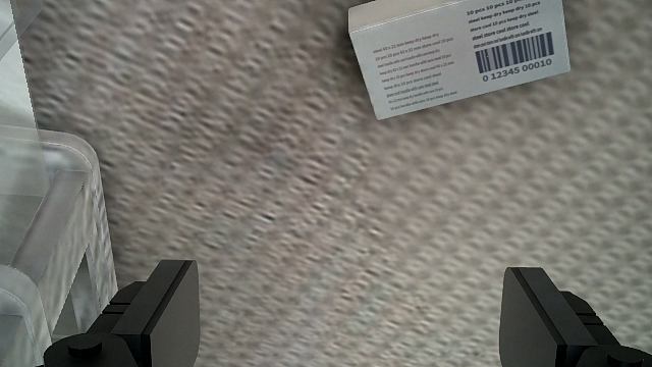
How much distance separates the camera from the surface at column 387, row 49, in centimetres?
The camera is 19.9 cm from the surface at column 387, row 49.
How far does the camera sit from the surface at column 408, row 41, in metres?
It's 0.197 m away.
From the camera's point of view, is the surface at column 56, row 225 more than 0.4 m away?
no
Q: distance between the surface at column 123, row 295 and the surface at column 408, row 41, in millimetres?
Looks like 102 mm.
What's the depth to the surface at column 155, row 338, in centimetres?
Its depth is about 12.1 cm.
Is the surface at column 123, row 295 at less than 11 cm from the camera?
no
